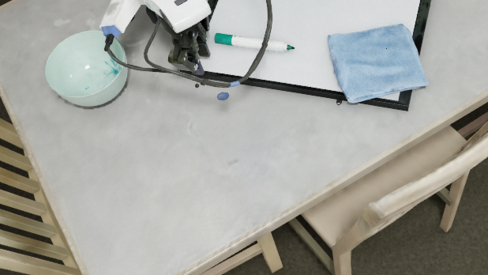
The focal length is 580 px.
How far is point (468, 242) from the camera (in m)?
1.70
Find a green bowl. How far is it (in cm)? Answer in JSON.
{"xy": [75, 68], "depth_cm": 111.4}
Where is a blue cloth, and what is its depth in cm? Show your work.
Location: (352, 56)
Endpoints: (334, 70), (417, 51)
Size in pixels = sqrt((417 - 334)**2 + (70 - 51)**2) = 85 px
Actual size ~ 15.5 cm
Distance from the camera = focal length * actual size / size in pixels = 580 * 15.5 / 85 = 105.8 cm
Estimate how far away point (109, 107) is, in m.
1.10
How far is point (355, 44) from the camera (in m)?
1.05
